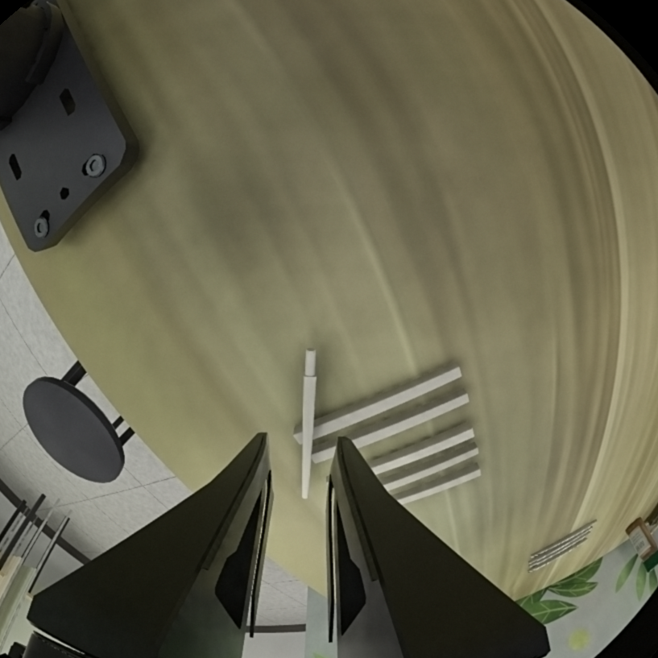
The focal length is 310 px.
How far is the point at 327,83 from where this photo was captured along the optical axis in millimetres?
94

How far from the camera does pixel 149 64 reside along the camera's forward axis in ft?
0.27

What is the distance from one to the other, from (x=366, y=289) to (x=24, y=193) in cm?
15.9

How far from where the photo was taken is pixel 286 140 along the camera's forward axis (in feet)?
0.34

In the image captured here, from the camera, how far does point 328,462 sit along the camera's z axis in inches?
6.39

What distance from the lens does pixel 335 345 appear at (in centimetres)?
13.5

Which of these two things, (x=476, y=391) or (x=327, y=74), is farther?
(x=476, y=391)

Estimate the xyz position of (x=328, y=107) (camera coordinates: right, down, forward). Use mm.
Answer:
(1, -84, 98)

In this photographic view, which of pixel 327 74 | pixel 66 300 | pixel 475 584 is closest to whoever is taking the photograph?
pixel 475 584

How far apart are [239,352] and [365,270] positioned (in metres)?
0.07

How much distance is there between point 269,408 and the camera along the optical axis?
14.7cm

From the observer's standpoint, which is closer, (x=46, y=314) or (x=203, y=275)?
(x=203, y=275)

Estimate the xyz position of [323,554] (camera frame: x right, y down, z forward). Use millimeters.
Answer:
(-1, 179, 205)

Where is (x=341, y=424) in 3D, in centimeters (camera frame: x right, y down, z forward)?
(0.6, 4.5, 14.4)

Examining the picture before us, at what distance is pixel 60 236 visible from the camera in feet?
0.32

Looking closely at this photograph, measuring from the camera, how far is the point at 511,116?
0.319ft

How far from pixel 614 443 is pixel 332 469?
0.863ft

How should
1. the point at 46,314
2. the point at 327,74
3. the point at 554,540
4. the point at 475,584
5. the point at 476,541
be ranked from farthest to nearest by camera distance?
1. the point at 46,314
2. the point at 554,540
3. the point at 476,541
4. the point at 327,74
5. the point at 475,584

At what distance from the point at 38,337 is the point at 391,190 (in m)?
1.44

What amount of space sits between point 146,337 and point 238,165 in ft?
0.29

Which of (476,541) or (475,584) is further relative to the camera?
(476,541)

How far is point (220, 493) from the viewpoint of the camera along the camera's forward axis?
0.180 feet

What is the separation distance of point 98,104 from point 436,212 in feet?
0.45
